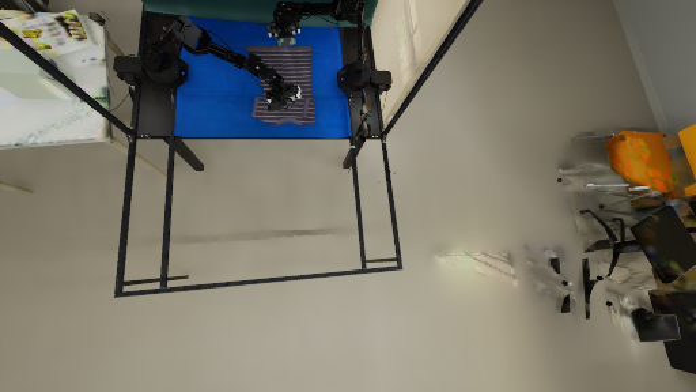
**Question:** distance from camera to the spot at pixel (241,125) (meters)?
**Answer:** 1.38 meters

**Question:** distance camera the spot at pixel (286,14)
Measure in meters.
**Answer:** 1.20 meters

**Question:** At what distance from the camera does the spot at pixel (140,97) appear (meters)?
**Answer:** 1.32 meters

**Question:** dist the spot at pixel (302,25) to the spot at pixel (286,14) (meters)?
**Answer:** 0.41 meters

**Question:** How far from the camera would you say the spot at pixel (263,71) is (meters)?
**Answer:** 1.13 meters

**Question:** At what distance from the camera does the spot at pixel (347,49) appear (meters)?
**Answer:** 1.60 meters

